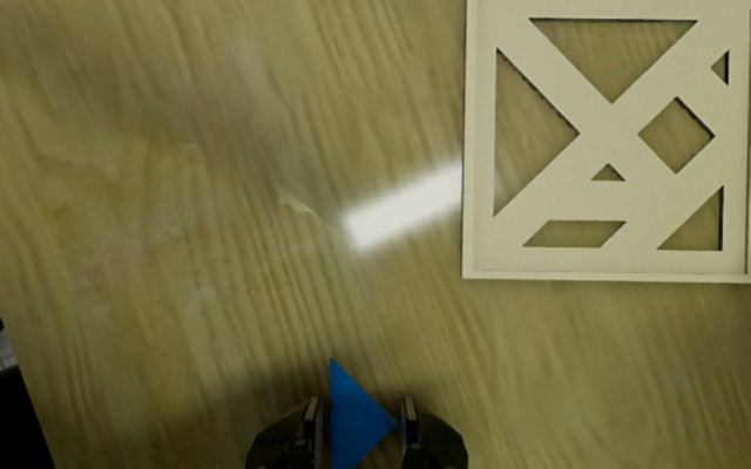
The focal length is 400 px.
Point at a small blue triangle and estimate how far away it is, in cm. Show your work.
Location: (362, 427)
Endpoints: (331, 413), (387, 412)
Size in pixels = √((387 − 331)² + (413 − 412)²) = 56 px
Physical size ≈ 2.5 cm
Depth = focal length × physical size ÷ size in pixels = 400 × 2.5 ÷ 56 = 17.9 cm
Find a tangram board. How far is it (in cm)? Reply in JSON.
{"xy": [678, 69], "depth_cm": 17.7}
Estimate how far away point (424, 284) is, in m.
0.181
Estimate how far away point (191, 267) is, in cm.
18.1
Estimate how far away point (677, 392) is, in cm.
18.0
